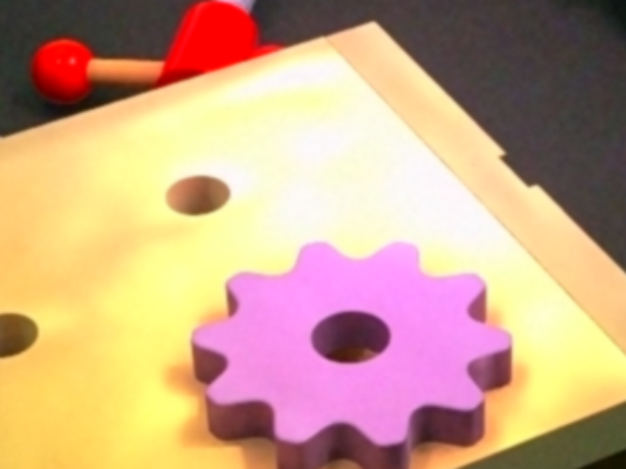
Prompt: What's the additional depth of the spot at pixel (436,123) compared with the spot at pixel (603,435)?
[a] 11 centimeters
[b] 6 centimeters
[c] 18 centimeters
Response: [b] 6 centimeters

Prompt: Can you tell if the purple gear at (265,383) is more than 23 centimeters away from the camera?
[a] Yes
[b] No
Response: [a] Yes

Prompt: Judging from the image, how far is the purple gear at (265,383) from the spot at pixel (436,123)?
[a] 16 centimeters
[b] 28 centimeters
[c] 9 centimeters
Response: [c] 9 centimeters

